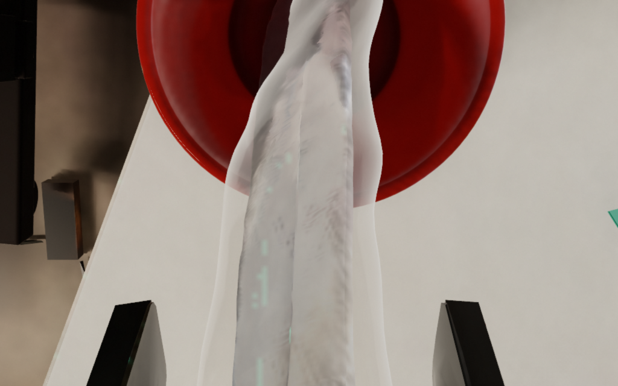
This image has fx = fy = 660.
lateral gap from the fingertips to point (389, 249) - Right by 3.7 centimeters
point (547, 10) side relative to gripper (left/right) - Right
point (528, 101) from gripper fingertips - 17.8 centimeters
